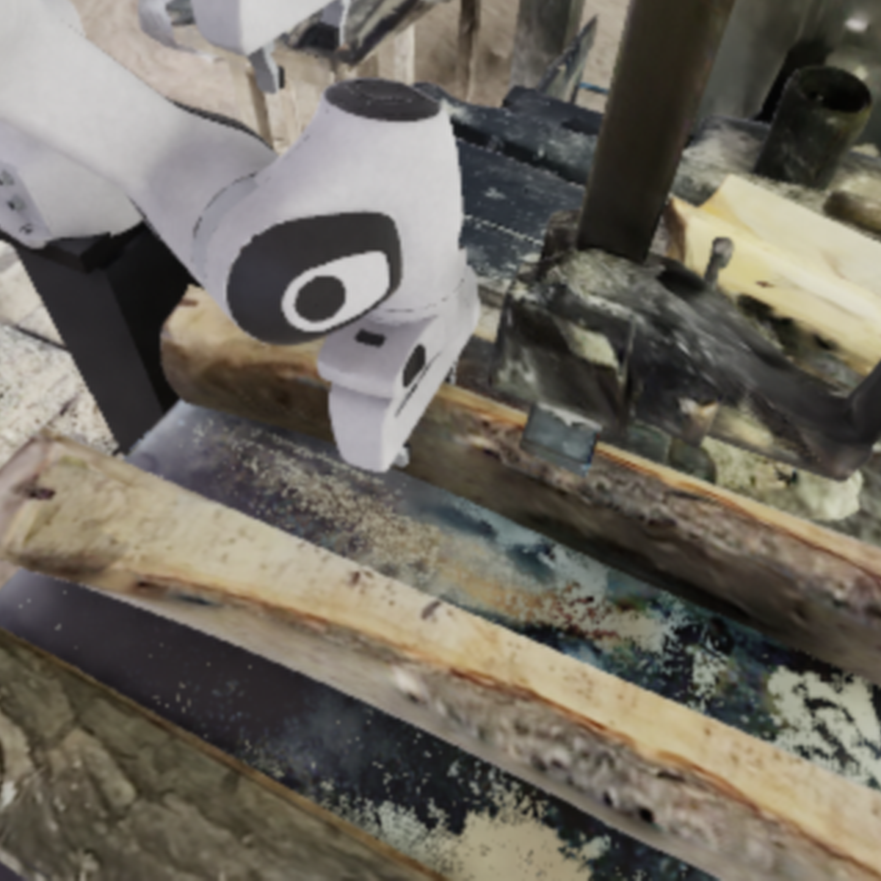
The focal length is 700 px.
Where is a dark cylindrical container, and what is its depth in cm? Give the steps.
Location: (791, 144)
Edge pixels: (776, 113), (852, 143)
Size in pixels = √((852 - 776)² + (143 - 113)²) = 82 px
True size ≈ 11.2 cm
Depth = focal length × true size / size in pixels = 700 × 11.2 / 82 = 95.6 cm
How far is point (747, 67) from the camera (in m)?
1.287
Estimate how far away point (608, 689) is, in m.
0.461
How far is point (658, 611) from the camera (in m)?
0.627
